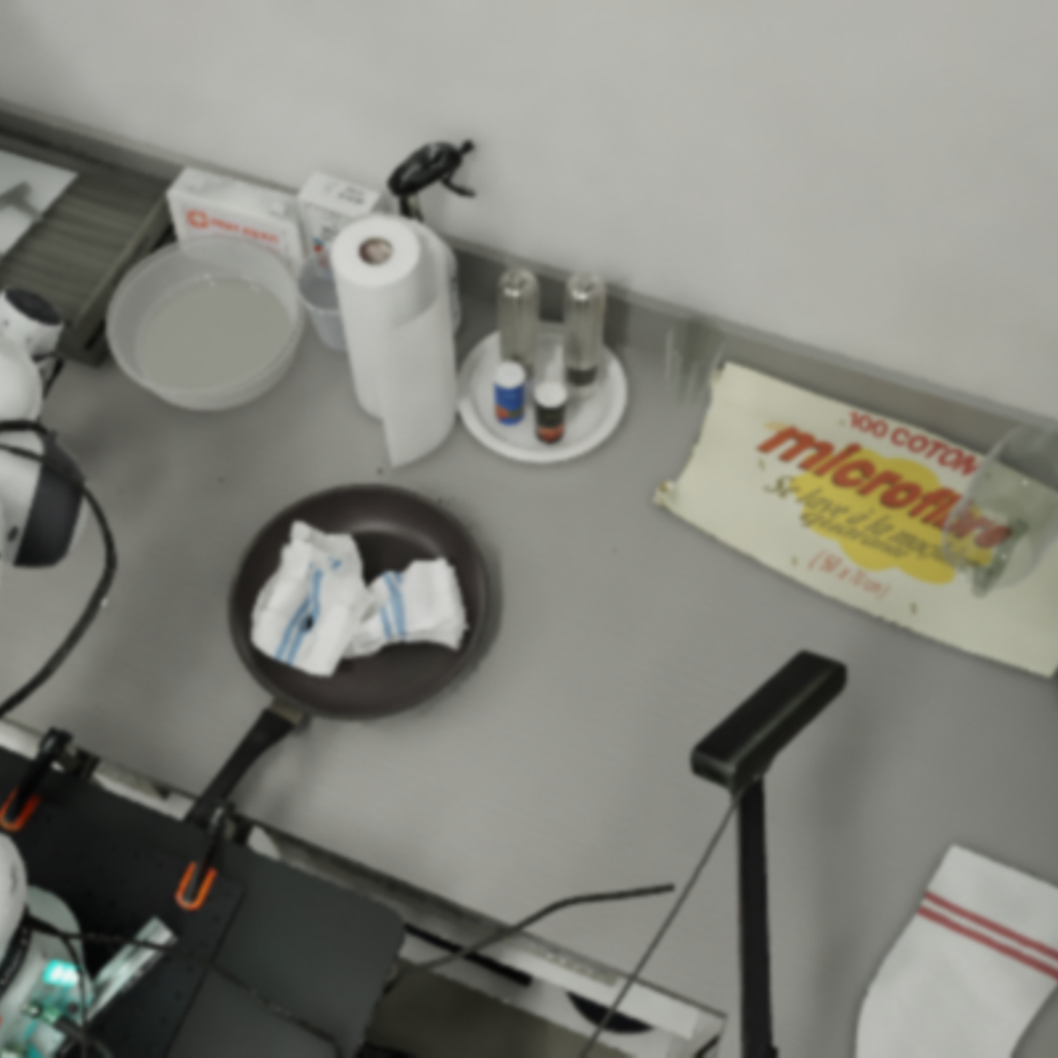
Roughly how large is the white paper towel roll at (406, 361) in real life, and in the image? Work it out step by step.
Real size ≈ 32.1 cm
Edges: (379, 211), (423, 454)
Size in pixels = √((423 - 379)² + (454 - 211)²) = 247 px
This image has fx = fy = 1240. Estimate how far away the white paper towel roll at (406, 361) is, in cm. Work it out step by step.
Distance from the camera = focal length × real size / size in pixels = 1240 × 32.1 / 247 = 161.1 cm
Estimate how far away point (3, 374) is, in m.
1.052
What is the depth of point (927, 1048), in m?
1.282
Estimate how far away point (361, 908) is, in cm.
123.3
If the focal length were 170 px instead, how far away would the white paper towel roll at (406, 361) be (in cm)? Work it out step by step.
Distance from the camera = focal length × real size / size in pixels = 170 × 32.1 / 247 = 22.1 cm
